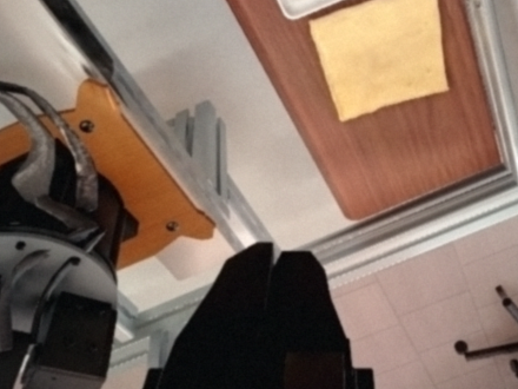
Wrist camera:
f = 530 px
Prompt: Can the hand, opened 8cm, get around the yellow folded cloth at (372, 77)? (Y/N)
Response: N

